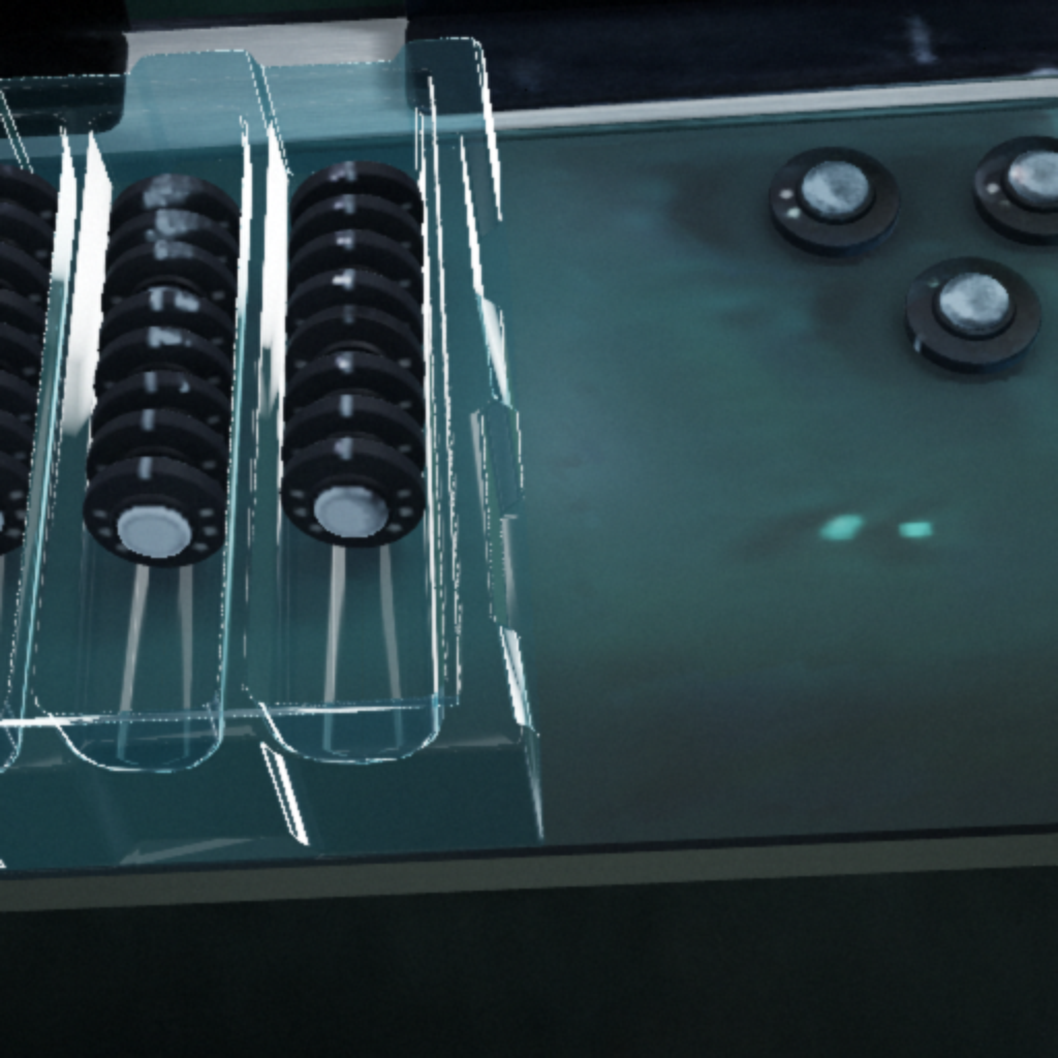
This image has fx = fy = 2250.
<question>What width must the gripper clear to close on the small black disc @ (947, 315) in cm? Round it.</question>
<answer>4 cm wide.</answer>
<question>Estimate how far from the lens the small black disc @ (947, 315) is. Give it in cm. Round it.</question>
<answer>I'd say 59 cm.</answer>
